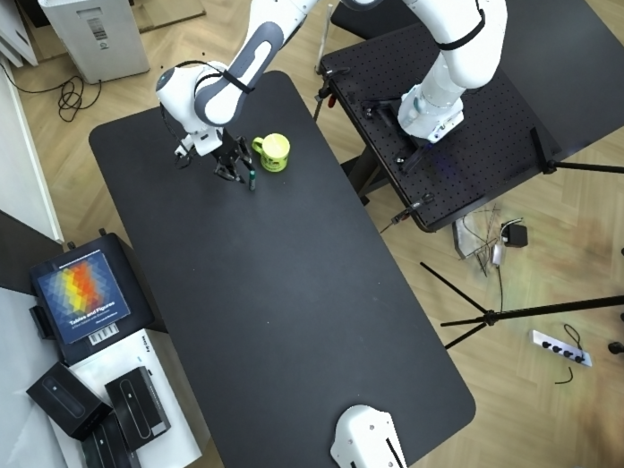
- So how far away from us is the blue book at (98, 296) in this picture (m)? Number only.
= 1.26
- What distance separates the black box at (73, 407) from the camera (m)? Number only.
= 1.03
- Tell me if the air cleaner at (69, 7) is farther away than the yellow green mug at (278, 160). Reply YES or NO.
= YES
